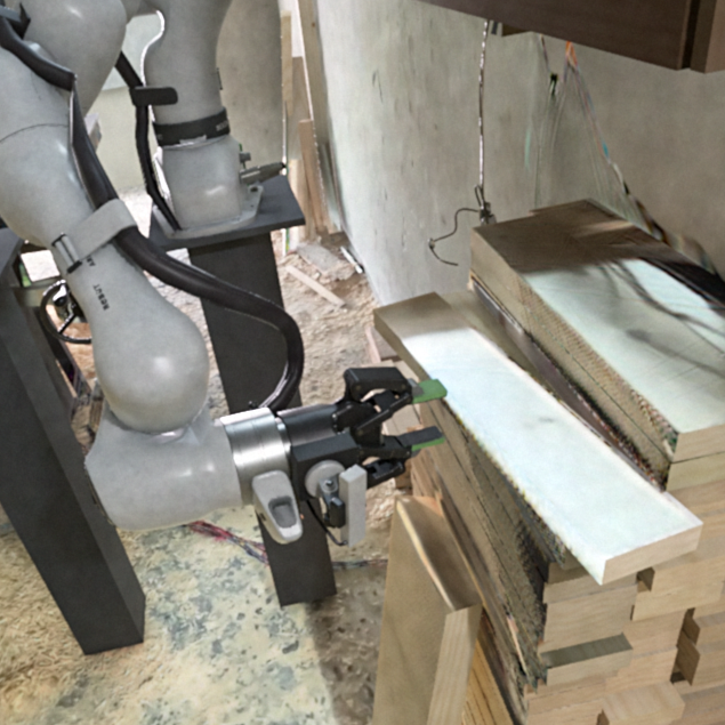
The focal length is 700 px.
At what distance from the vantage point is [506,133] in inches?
49.45

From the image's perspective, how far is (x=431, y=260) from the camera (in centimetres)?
190.7

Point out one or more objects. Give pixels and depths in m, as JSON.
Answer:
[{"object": "wooden plank", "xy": [549, 459], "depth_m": 0.631}]

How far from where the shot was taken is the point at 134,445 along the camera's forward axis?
0.619 metres

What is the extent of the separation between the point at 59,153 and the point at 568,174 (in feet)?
2.336

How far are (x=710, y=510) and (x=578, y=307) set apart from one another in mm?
229

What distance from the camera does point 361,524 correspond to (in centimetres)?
62.3

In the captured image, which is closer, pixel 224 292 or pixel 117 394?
pixel 117 394

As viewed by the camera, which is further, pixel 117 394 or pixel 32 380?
pixel 32 380

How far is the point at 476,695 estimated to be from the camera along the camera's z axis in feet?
3.202

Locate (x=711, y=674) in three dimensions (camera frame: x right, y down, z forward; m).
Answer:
(0.376, 0.338, 0.759)

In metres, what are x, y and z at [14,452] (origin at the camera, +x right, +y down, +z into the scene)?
(-0.626, 0.163, 1.210)

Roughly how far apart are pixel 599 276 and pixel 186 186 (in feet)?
1.979

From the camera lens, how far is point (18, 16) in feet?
2.303

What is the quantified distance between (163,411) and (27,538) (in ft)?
3.090

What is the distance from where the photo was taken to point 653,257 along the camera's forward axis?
31.87 inches

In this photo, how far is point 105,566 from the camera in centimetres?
138.8

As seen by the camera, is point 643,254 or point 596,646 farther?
point 643,254
